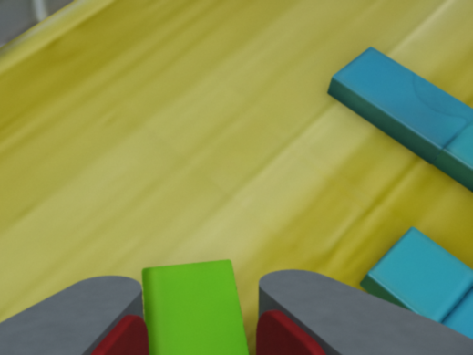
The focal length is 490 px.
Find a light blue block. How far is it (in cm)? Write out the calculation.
Position in the image: (405, 119)
Edges: (347, 64), (453, 137)
Size in pixels = sqrt((453 - 347)**2 + (137 - 64)**2) = 129 px
Physical size ~ 5.7 cm
Distance = focal length * physical size / size in pixels = 490 * 5.7 / 129 = 21.7 cm
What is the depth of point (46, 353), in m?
0.10
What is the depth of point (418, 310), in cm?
17.0
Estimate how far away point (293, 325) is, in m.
0.11
